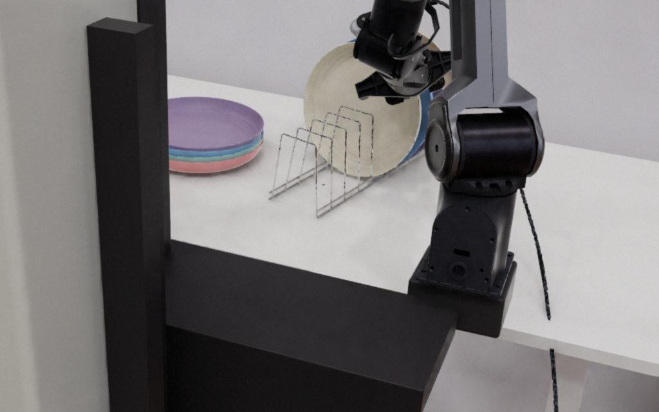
- Judging from the image, how far is the blue plate at pixel (179, 153) from pixel (31, 78)?
- 0.78 m
- What's the depth to the plate rack at pixel (278, 194)?
- 1.32 m
- Depth estimate for the blue plate at pixel (179, 153), please.
- 1.34 m
- Judging by depth only, is pixel (430, 187) nearer to the viewer than pixel (26, 222)? Reply YES or NO.
- NO
- The pink plate at pixel (222, 166) is how far from the camera?
- 1.36 m
- The purple plate at pixel (212, 132) from pixel (628, 200), distance?
- 0.64 m
- Need the closer of pixel (628, 200) and pixel (31, 78) to the camera.
- pixel (31, 78)
- In this picture, how far from the camera is the purple plate at pixel (212, 132)?
- 1.45 m
